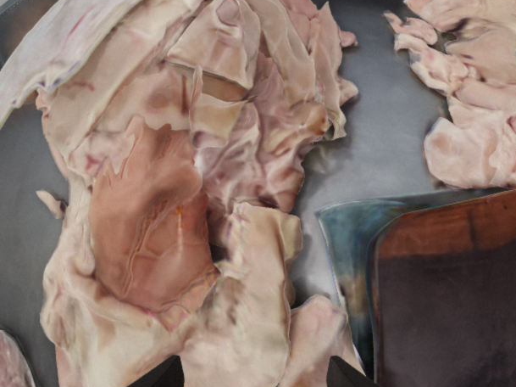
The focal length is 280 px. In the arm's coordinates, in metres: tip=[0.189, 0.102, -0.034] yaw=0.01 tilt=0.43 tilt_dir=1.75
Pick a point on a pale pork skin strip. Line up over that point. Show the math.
Pale pork skin strip: at (91, 23)
Where the gripper would land: (264, 333)
Error right in the image ≈ -0.102 m
Error up in the image ≈ 0.175 m
Image right, in the arm's axes = (cos(yaw), sin(yaw)) = (cos(0.01), sin(0.01)) = (1.000, 0.010)
Image up, in the arm's axes = (-sin(yaw), cos(yaw)) = (-0.010, 1.000)
Move = error right × image right + error up × image up = -0.102 × (1.000, 0.010) + 0.175 × (-0.010, 1.000) = (-0.104, 0.174) m
Goal = tip + move = (0.189, 0.102) + (-0.104, 0.174) = (0.085, 0.276) m
Length of the move = √((-0.104)² + 0.174²) = 0.203 m
Lined up to begin with (within 0.02 m)? 0.203 ≥ 0.02, so no
